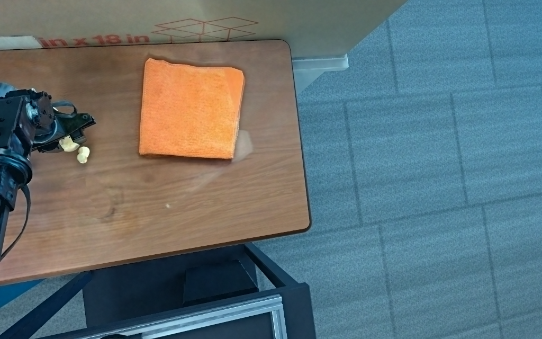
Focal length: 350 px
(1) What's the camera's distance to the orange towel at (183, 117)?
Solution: 1.8 ft.
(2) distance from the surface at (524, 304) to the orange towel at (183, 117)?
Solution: 5.7 ft.
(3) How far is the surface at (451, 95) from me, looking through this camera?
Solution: 4.9 ft.
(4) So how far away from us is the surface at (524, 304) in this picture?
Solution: 5.0 ft.
